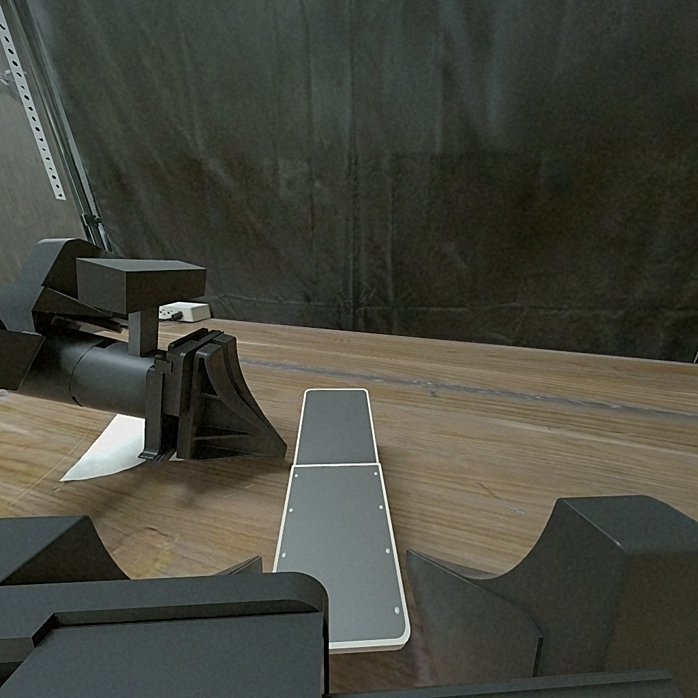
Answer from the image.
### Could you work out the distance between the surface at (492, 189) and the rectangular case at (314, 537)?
roughly 68 cm

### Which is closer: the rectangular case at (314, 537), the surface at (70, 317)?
The rectangular case at (314, 537), it seems.

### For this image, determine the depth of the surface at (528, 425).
32 cm.

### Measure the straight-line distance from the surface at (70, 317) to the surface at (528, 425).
Straight line: 48 cm.

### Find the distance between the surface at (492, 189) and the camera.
The surface at (492, 189) sits about 53 cm away.

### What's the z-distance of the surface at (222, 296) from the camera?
About 76 cm.

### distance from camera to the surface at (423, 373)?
It's roughly 45 cm from the lens.

